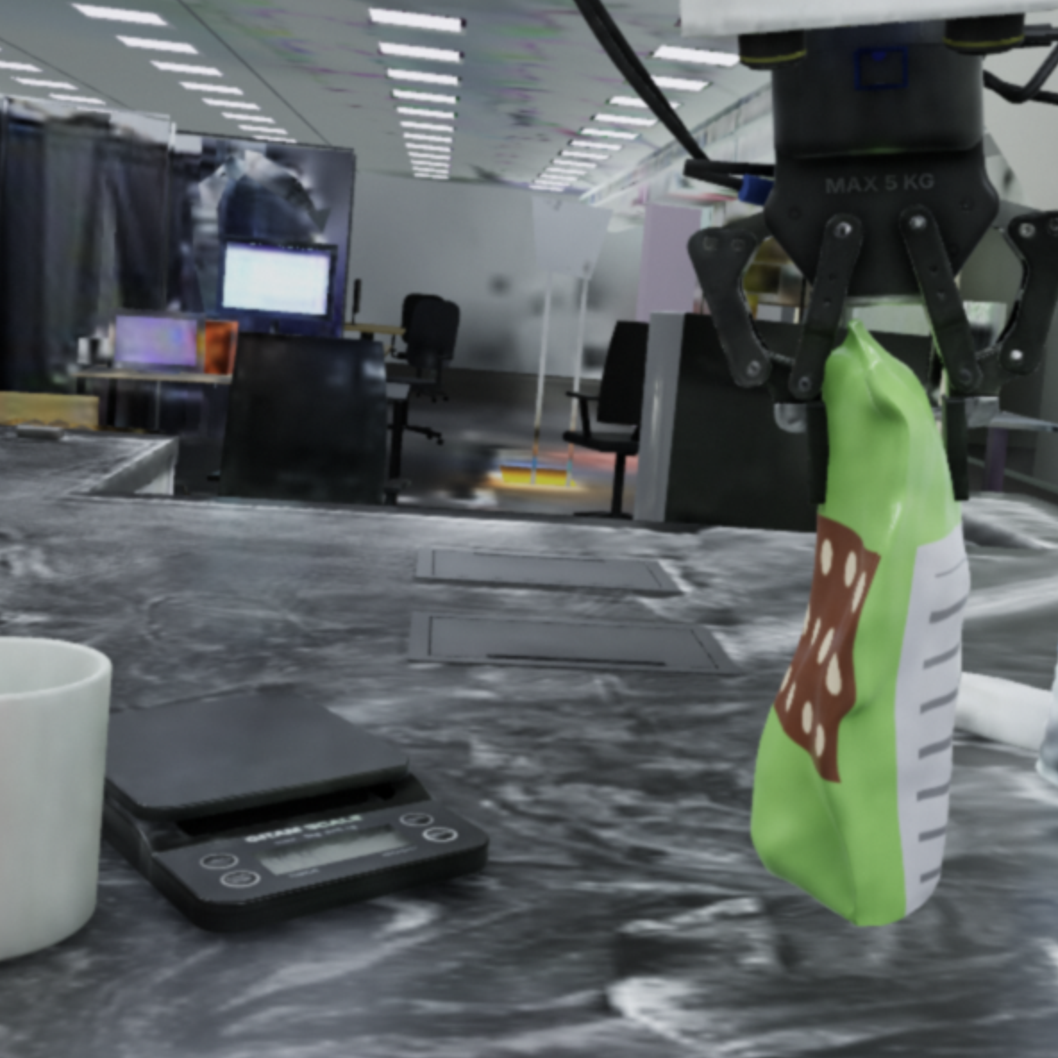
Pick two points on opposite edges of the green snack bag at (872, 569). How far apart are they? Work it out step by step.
True size ≈ 19.0 cm
Edge pixels: (839, 914), (893, 357)
Size in pixels = √((893 − 839)² + (914 − 357)²) = 560 px
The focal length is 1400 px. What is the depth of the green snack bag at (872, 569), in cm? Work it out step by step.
Depth = focal length × true size ÷ size in pixels = 1400 × 19.0 ÷ 560 = 47.5 cm
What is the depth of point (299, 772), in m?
0.618
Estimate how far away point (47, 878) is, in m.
0.495
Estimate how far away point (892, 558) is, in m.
0.447
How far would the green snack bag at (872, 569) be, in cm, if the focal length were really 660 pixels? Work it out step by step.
Depth = focal length × true size ÷ size in pixels = 660 × 19.0 ÷ 560 = 22.4 cm
